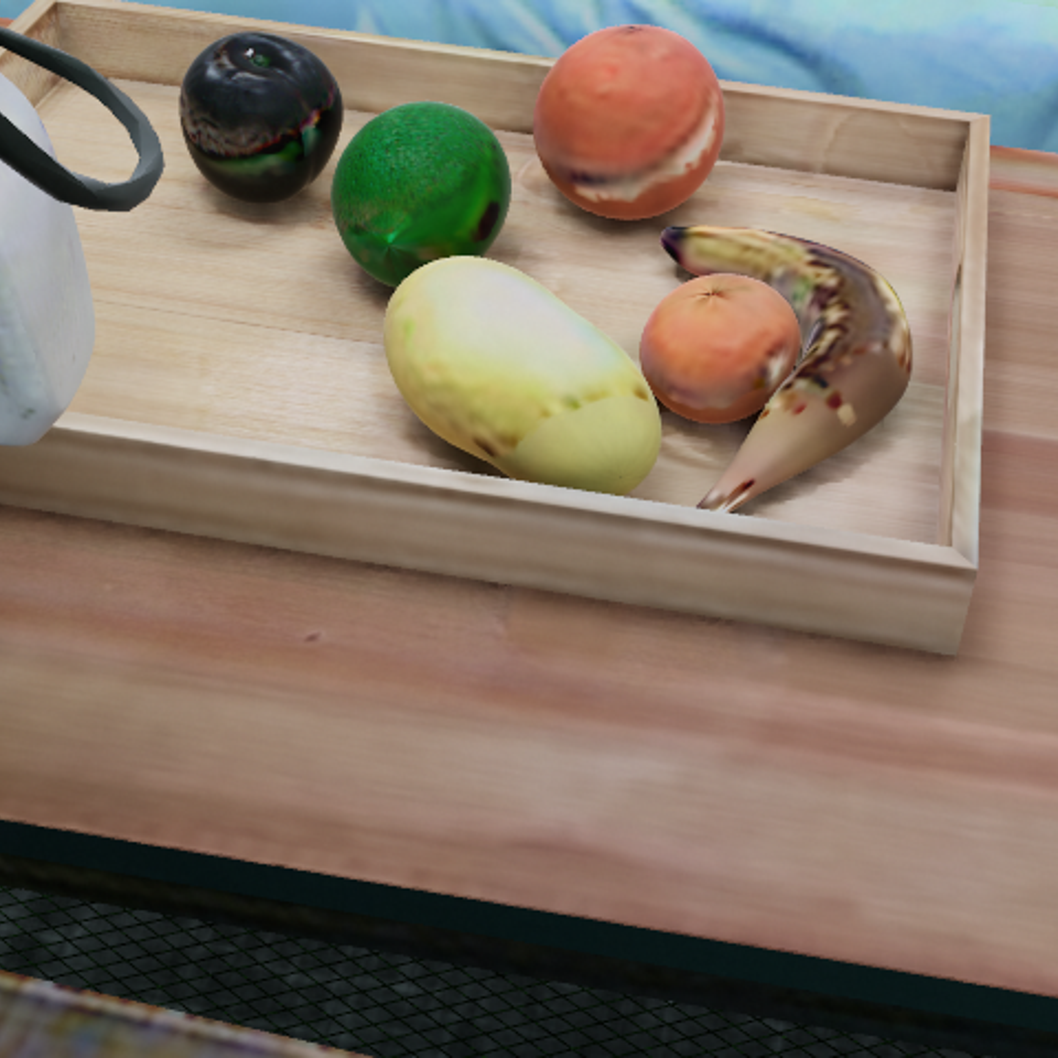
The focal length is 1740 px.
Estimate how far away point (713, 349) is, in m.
0.57
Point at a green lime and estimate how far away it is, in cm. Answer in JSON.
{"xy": [444, 159], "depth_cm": 61.3}
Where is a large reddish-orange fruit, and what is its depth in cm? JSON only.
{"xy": [618, 117], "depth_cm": 65.4}
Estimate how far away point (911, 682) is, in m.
0.52
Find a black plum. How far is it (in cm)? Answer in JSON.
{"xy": [289, 122], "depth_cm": 66.1}
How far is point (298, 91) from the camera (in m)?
0.66
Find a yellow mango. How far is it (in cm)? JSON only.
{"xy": [534, 362], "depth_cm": 53.3}
